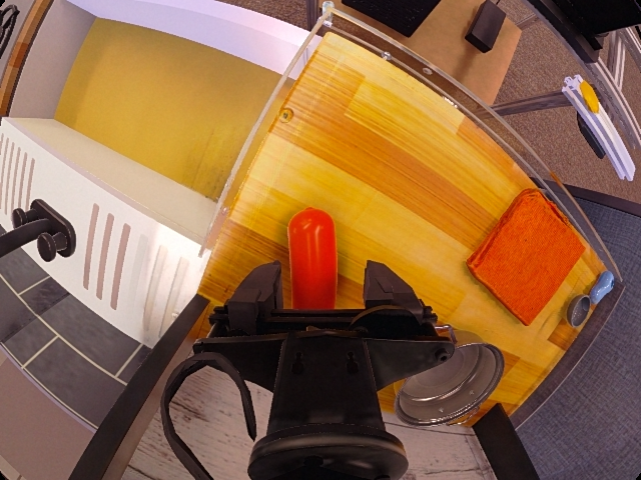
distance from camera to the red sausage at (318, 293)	0.151 metres.
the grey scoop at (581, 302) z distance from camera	0.192 metres.
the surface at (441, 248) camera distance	0.175 metres.
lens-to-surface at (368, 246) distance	0.174 metres.
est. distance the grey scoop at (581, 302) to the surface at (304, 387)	0.311 metres.
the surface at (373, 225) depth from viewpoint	0.170 metres.
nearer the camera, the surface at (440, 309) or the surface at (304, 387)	The surface at (304, 387).
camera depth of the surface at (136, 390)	0.095 metres.
